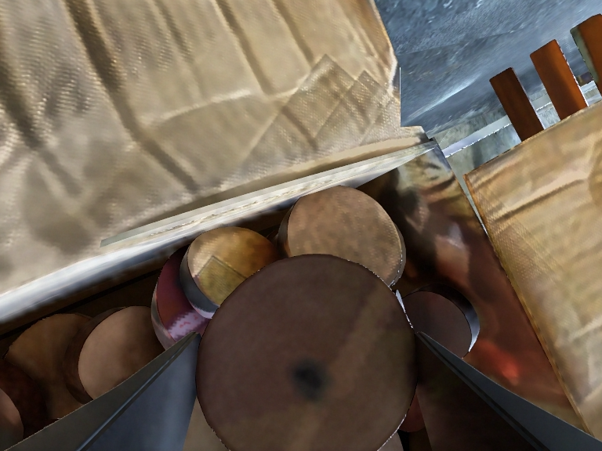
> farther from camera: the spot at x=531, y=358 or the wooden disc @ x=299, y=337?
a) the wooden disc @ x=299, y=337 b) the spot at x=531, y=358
b)
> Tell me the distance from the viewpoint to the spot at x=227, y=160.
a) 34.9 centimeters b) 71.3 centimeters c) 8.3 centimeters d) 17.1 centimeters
d)
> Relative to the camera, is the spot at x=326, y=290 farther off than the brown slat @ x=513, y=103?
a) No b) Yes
a)
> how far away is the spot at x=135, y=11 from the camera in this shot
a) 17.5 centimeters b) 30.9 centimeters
a)
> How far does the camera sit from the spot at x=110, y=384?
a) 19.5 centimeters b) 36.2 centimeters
a)
